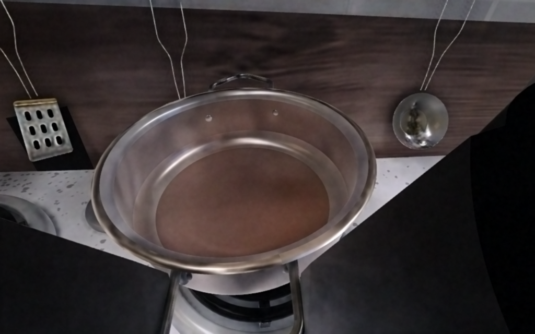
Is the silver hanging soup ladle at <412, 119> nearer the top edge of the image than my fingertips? yes
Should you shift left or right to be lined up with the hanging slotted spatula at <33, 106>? left
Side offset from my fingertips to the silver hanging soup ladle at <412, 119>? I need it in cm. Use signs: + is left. -14.0
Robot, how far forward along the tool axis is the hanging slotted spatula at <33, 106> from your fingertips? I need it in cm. 14.6
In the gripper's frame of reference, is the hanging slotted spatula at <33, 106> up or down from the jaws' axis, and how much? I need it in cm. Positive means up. +3.6
